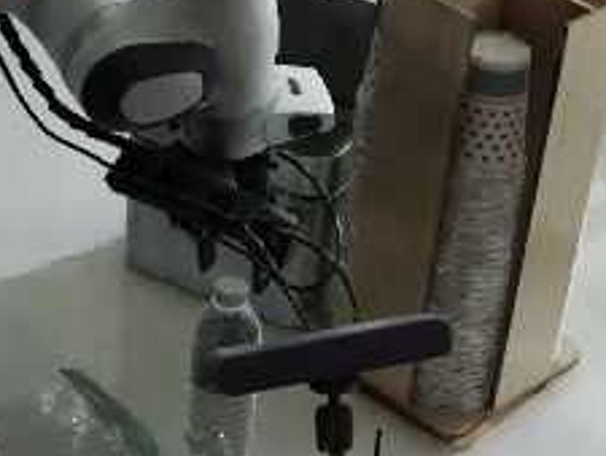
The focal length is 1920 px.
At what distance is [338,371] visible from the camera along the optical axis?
4.312 ft

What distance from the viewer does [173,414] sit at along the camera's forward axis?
1.91m

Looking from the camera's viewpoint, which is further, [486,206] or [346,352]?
[486,206]

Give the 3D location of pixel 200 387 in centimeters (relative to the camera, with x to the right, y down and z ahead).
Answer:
(-9.6, 14.9, 179.6)

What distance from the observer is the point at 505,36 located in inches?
69.03

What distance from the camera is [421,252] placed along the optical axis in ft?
5.98

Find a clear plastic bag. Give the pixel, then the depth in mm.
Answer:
(90, 449), 1822 mm

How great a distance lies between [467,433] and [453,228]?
0.743ft

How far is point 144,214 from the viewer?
205.7 cm

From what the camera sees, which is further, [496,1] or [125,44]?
[496,1]

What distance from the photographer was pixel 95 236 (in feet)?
7.06

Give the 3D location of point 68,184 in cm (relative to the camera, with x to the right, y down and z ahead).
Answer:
(-27.1, -5.0, 223.2)

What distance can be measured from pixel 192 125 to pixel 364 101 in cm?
27.7

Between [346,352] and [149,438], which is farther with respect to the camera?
[149,438]

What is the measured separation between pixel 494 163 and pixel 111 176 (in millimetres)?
370

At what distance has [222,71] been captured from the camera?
1.54 m

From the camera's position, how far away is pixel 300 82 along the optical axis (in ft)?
5.36

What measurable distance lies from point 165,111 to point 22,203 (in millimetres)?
707
